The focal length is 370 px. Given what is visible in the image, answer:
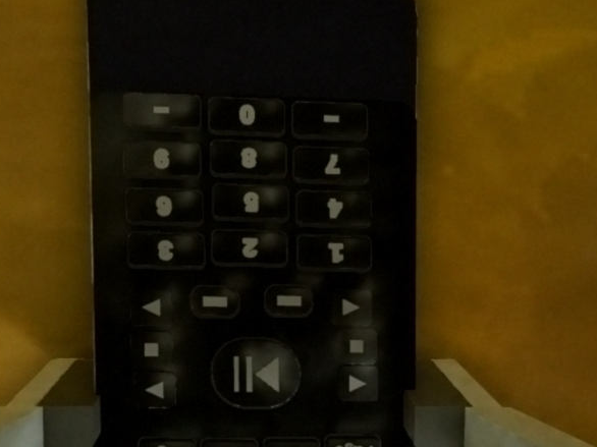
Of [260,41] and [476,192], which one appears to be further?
[476,192]

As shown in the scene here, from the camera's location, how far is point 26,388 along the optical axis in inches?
2.58

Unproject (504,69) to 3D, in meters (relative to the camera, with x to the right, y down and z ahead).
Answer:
(0.040, -0.031, 0.076)

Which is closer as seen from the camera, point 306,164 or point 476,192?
point 306,164

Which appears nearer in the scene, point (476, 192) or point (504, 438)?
point (504, 438)

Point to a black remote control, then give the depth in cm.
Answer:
[246, 254], 6.5 cm

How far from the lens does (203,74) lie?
0.06m

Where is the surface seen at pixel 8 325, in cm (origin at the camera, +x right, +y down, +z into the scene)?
(-6.8, 2.3, 8.4)

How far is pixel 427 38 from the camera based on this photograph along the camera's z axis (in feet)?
0.25

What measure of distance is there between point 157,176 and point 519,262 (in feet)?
0.27

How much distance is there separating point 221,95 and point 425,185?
57 mm

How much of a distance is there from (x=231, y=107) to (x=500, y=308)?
8.0 cm

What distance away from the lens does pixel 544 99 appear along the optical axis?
76 mm

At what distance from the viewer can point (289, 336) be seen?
0.228 feet

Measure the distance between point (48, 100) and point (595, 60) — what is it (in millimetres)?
109

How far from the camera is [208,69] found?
0.06 m

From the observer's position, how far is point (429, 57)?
0.08m

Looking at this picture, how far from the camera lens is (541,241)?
9.0cm
